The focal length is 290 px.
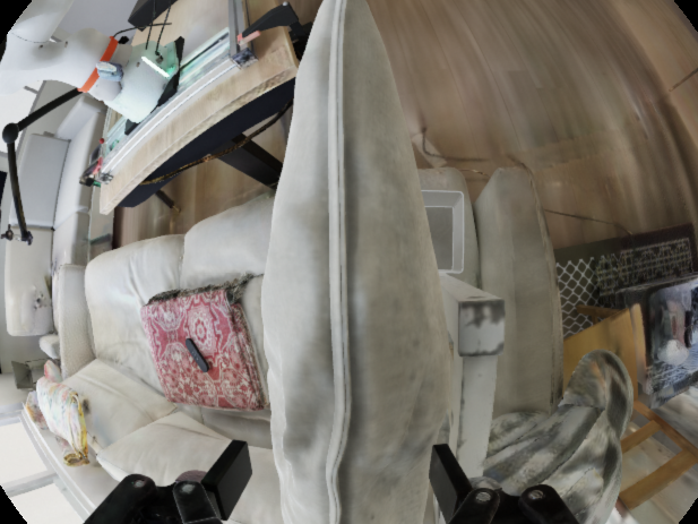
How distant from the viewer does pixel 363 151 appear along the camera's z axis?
0.363ft

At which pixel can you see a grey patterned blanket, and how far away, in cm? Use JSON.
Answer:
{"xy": [599, 374], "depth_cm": 29.5}

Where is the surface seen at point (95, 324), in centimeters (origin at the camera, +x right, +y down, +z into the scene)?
(-140.5, 33.9, 112.3)

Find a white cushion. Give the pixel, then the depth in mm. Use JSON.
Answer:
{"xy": [349, 355], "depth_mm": 97}

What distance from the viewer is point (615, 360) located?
1.016ft

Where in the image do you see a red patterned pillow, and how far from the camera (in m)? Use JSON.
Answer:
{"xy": [199, 316], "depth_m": 0.700}

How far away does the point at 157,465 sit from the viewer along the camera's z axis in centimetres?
47.5

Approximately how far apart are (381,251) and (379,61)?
0.100m

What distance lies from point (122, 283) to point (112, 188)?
0.650 m

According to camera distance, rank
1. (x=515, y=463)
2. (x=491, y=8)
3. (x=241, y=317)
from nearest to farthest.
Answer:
(x=515, y=463), (x=241, y=317), (x=491, y=8)

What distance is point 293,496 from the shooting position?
11.0 cm

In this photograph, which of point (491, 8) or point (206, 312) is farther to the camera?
point (491, 8)

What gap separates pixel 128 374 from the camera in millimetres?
1016

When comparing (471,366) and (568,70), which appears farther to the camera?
(568,70)

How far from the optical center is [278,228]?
0.115 m

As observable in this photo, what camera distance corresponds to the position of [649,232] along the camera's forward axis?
737 millimetres

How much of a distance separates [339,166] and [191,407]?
114.2 cm

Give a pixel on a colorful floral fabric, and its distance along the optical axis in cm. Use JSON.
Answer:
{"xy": [72, 427], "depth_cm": 53.4}

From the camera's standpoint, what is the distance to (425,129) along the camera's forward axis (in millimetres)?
1068

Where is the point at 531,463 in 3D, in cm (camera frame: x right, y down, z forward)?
(26.8, 29.7, 28.8)

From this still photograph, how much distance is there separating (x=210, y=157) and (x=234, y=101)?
0.149m
